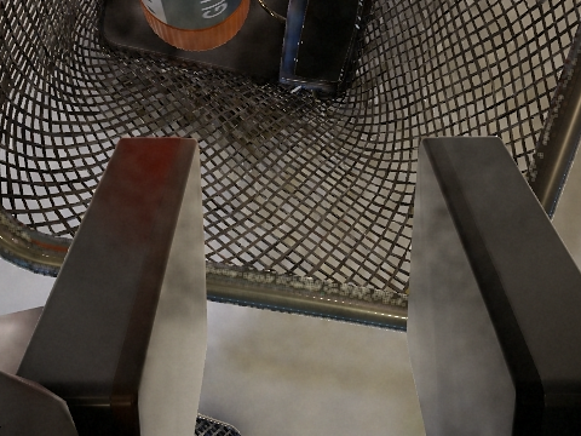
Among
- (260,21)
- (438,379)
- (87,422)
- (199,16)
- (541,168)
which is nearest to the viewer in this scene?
(87,422)

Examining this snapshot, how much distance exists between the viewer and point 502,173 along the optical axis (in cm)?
7.1

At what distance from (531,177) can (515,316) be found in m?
0.106

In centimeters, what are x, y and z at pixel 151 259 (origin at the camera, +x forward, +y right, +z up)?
(5.8, -0.9, -0.3)

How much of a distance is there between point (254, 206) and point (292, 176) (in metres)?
0.070

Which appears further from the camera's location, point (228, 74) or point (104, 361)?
point (228, 74)

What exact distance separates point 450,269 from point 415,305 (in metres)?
0.017

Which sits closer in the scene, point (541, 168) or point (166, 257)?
point (166, 257)

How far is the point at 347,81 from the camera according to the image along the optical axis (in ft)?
0.820

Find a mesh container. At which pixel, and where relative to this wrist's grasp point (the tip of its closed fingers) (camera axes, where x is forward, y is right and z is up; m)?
[573, 99], offset (0.063, 0.044, 0.021)

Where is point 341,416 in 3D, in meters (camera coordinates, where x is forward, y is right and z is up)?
(0.295, 0.016, -0.063)

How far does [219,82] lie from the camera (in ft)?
0.770

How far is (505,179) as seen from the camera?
7.0cm

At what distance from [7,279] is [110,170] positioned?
0.205 m

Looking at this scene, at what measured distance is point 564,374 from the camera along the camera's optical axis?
0.155 feet

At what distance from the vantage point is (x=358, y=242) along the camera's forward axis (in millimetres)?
178

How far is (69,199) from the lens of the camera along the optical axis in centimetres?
25.8

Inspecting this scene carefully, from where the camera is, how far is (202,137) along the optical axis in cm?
20.5
